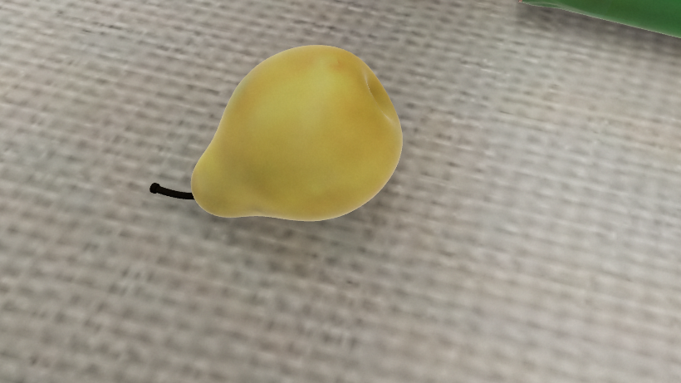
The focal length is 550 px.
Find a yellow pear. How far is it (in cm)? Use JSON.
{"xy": [330, 115], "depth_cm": 20.1}
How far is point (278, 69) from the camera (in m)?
0.21
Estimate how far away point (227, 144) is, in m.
0.21
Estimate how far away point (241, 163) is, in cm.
20.9
